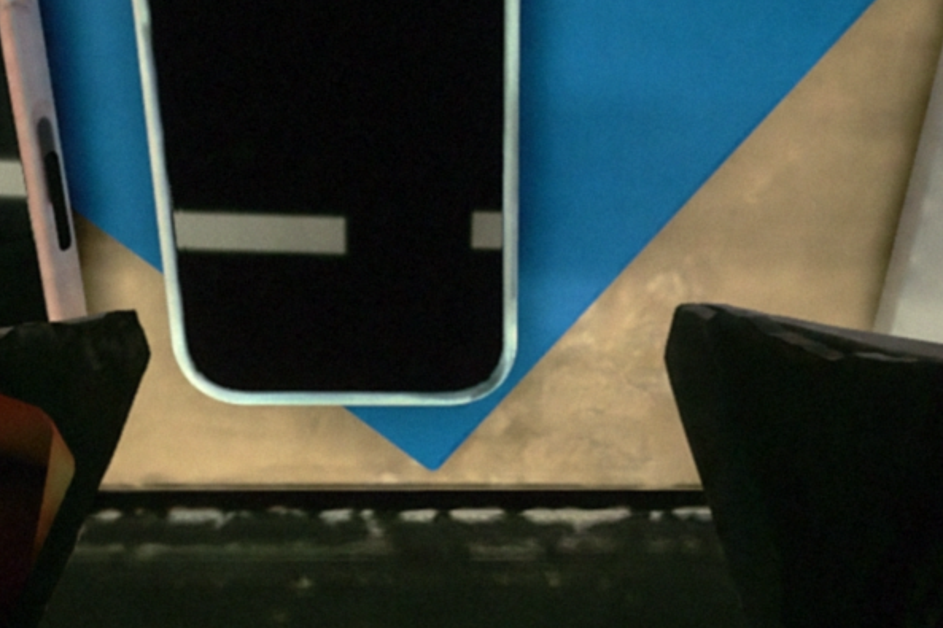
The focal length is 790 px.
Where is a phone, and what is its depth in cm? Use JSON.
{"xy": [360, 244], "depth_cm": 16.5}
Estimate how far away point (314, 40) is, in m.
0.15
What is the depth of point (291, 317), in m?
0.17
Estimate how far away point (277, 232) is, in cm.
16.5
